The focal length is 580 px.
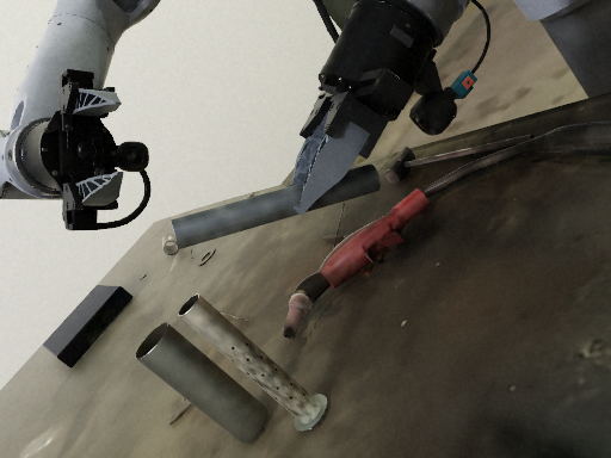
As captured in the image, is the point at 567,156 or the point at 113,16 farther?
the point at 113,16

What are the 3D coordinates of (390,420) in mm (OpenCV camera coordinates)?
(64, 144, 433)

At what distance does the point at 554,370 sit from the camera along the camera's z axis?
36.4 cm

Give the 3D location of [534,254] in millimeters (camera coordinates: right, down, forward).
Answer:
(181, 20, 457)

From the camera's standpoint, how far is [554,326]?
389mm

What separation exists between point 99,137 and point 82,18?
26.2cm

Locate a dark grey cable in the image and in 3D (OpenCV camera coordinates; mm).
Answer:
(562, 138), at (224, -78, 502)

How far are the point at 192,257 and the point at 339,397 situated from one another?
740 millimetres

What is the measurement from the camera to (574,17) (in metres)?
0.68

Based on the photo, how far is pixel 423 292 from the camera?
52.4 centimetres

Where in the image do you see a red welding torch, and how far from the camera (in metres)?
[355, 252], 0.618 metres

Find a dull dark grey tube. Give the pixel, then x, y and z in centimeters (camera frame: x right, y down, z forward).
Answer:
(230, 403), at (-6.8, 15.9, 52.6)

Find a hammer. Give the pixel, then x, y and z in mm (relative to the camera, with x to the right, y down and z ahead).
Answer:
(403, 156), at (125, -92, 733)

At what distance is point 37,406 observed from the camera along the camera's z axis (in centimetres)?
118.1

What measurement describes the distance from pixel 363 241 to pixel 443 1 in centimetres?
27.6

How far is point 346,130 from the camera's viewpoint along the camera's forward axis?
0.40 meters

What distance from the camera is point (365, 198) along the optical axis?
2.545 ft

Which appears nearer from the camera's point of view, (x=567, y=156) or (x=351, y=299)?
(x=567, y=156)

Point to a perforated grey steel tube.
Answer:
[257, 361]

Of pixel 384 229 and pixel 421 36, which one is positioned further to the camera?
pixel 384 229

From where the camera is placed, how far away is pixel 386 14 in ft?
1.33

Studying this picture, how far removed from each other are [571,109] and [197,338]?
0.57 meters

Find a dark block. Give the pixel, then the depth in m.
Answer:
(74, 327), 1.285 m
